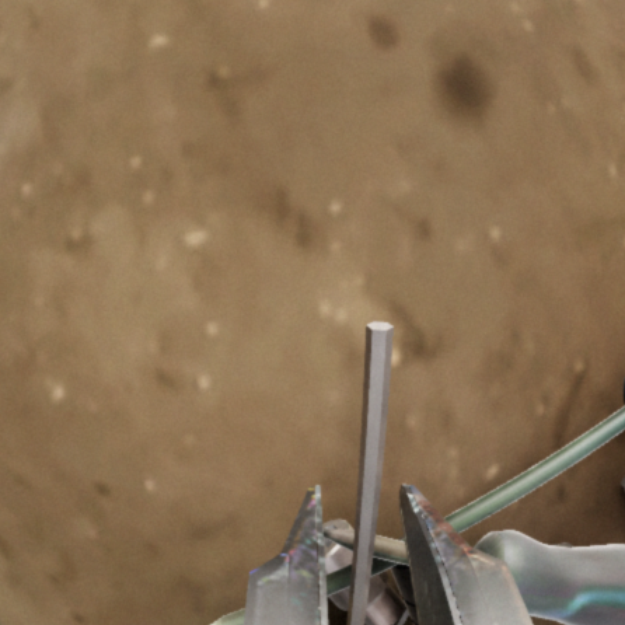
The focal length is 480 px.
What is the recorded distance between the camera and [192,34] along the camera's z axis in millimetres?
125

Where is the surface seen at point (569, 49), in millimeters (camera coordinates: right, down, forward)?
(85, -90, 126)

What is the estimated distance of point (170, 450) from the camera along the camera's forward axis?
13.6 cm

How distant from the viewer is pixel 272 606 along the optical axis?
61 mm

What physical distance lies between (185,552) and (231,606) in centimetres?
2.7

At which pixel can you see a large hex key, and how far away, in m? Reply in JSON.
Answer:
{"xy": [383, 353], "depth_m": 0.087}

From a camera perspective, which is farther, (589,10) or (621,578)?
(589,10)

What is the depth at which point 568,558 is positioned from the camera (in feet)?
0.35

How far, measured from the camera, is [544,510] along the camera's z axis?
14.0 centimetres

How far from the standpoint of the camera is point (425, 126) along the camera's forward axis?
12.9cm

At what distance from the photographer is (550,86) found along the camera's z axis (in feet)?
0.42

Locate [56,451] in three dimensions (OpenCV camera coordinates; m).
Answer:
(-0.084, 0.044, 0.136)

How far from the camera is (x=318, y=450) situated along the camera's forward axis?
137 millimetres

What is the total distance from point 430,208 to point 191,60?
83 millimetres

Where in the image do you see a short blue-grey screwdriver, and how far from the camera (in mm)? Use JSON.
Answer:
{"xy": [575, 586], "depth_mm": 100}

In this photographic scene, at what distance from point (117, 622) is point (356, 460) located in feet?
0.38

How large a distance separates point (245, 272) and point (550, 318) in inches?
3.64
